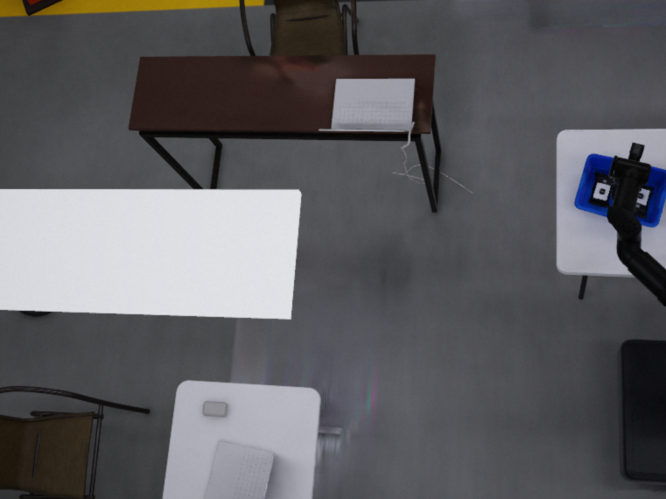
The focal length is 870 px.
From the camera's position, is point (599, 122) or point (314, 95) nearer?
point (314, 95)

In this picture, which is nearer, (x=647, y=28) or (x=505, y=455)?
(x=505, y=455)

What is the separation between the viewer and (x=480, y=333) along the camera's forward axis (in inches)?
161.98

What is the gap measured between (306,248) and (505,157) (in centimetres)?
109.3

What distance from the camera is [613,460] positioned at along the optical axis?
3853 millimetres

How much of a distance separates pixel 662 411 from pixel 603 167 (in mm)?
1057

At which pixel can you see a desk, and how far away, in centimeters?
[171, 94], 367.3 centimeters

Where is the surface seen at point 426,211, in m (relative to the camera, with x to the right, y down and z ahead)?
(0.467, -0.190, 4.333)

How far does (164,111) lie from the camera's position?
3.657 meters

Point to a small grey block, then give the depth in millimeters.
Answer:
[216,410], 3448 millimeters

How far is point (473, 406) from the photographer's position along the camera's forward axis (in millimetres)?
4027

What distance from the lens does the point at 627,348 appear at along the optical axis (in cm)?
372.9

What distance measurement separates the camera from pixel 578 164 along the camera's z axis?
3.481 metres

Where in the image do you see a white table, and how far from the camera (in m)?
(290, 413), 3.421 m

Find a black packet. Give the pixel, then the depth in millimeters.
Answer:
(598, 191), 3398 millimeters

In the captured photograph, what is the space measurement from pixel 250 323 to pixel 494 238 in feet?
4.182

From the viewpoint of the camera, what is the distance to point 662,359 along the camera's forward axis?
368.6 centimetres

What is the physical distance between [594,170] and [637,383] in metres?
0.941

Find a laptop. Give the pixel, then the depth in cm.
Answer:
(396, 106), 345.0 cm

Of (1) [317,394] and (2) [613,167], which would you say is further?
(1) [317,394]

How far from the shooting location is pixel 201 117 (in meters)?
3.616

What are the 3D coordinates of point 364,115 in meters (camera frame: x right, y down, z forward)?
(0.126, -0.532, 3.466)
